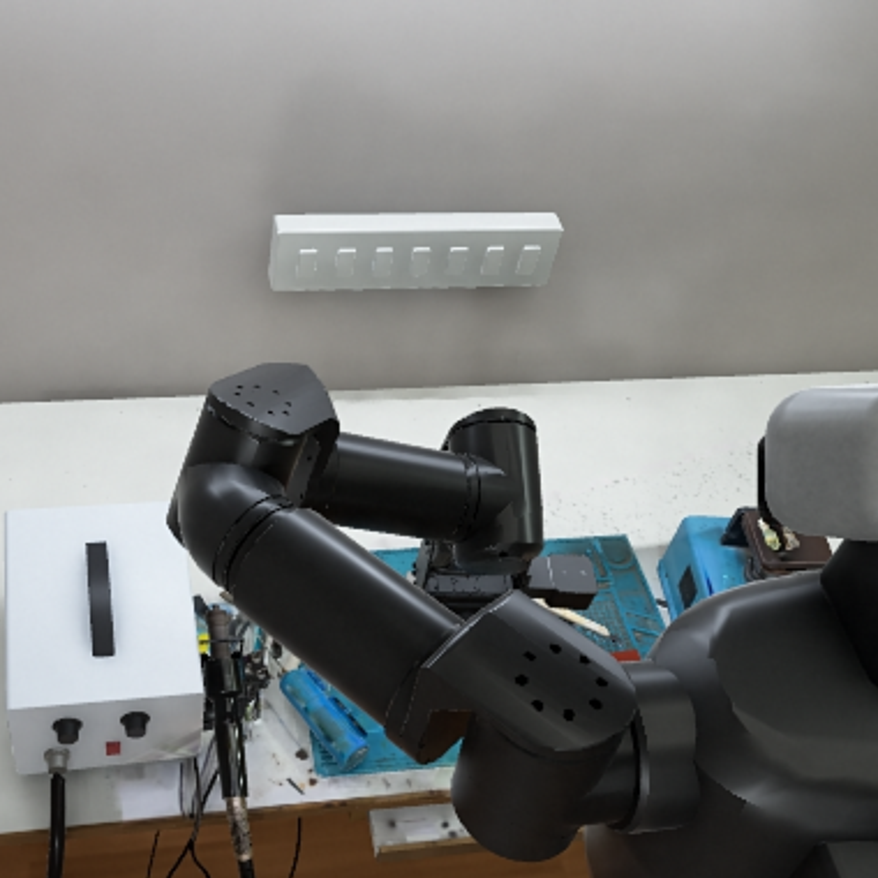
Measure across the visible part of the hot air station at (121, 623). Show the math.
True size: about 27.4 cm
Opposite edges: (115, 504), (130, 761)
Size in the image = sqrt((130 - 115)^2 + (761 - 504)^2) = 257 px
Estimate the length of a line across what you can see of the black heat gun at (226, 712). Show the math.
True size: about 16.2 cm
Opposite edges: (219, 642), (237, 806)
Size in the image = sqrt((237 - 219)^2 + (806 - 642)^2) = 165 px
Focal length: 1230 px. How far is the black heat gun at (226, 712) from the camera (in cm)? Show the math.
Distance from the camera = focal length * true size / size in the image = 1230 * 16.2 / 165 = 120.8 cm
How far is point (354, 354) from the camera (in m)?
1.628
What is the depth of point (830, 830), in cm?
69.4
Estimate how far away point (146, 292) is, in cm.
148.7
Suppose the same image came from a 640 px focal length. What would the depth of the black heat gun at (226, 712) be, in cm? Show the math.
Distance from the camera = focal length * true size / size in the image = 640 * 16.2 / 165 = 62.8 cm
